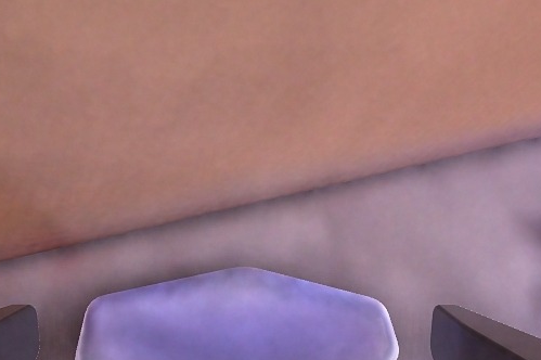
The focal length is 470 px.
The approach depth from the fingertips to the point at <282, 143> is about 16 mm.
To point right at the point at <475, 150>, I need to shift 63 mm to the right and 31 mm up.
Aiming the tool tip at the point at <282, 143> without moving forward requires 10 mm to the right and 36 mm up.
